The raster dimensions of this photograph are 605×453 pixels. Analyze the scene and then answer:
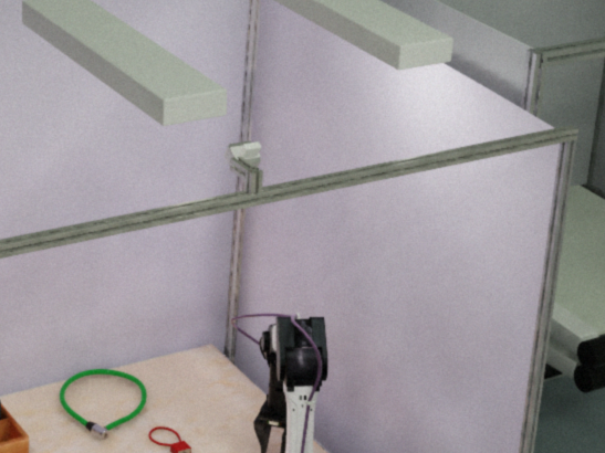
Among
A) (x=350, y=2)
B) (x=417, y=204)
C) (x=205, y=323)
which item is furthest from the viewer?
(x=205, y=323)

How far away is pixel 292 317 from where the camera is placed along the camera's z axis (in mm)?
3248

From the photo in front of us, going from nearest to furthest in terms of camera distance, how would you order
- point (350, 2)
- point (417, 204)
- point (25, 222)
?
point (350, 2) < point (417, 204) < point (25, 222)

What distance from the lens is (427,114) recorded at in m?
3.30

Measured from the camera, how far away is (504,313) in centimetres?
318.8

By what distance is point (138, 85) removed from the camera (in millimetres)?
2680

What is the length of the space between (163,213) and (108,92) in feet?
3.98

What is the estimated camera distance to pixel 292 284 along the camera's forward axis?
3.85 metres

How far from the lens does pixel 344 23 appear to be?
119.46 inches

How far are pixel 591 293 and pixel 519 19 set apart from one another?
785 millimetres

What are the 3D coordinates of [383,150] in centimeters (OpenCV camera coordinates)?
(15.9, -15.0, 345.1)

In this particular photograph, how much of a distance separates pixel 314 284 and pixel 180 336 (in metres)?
0.44

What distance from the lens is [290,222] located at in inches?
150.03

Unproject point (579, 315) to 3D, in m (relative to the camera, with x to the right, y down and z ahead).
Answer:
(0.687, 0.221, 4.338)

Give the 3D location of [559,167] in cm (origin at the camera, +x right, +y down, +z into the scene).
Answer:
(43.3, -10.0, 294.6)

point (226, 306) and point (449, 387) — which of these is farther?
point (226, 306)

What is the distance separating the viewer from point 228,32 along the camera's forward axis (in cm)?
378.7

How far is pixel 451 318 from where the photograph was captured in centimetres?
334.3

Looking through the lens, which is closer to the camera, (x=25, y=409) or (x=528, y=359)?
(x=528, y=359)

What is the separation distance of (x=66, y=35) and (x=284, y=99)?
37.29 inches

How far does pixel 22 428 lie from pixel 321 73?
0.98 metres

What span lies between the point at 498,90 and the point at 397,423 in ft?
2.34

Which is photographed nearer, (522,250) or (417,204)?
(522,250)
